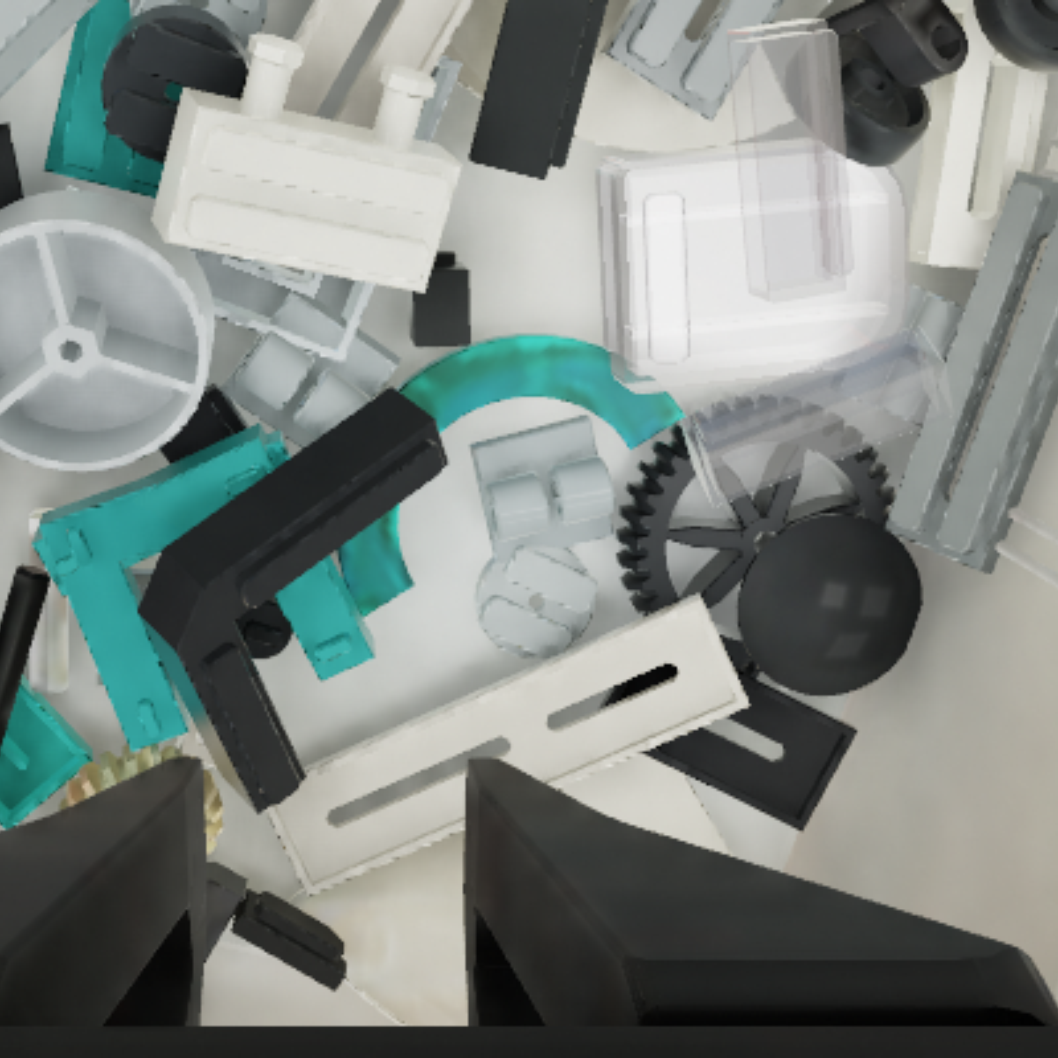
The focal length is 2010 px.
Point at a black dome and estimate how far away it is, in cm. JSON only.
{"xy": [805, 636], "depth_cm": 26.2}
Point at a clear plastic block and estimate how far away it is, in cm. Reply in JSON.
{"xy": [781, 411], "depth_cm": 24.7}
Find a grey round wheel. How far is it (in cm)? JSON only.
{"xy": [48, 273], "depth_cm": 23.0}
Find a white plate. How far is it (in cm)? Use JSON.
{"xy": [464, 720], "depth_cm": 26.6}
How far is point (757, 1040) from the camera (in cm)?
8.4
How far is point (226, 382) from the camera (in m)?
0.256
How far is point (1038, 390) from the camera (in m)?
0.244
